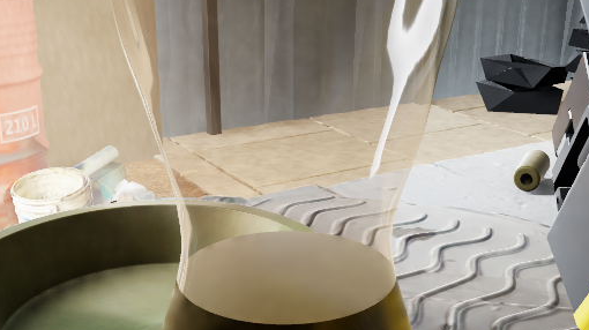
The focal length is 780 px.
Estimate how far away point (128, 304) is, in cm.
28.7
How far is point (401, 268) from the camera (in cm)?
33.2
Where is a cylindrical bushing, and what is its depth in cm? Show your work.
Pixel: (537, 166)
Endpoints: (519, 163), (543, 177)
Size in pixels = √((543 - 519)² + (177 - 163)²) = 28 px
Physical size ≈ 1.5 cm
Distance from the camera = focal length × physical size / size in pixels = 780 × 1.5 / 28 = 41.8 cm
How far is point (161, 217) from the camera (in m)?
0.325
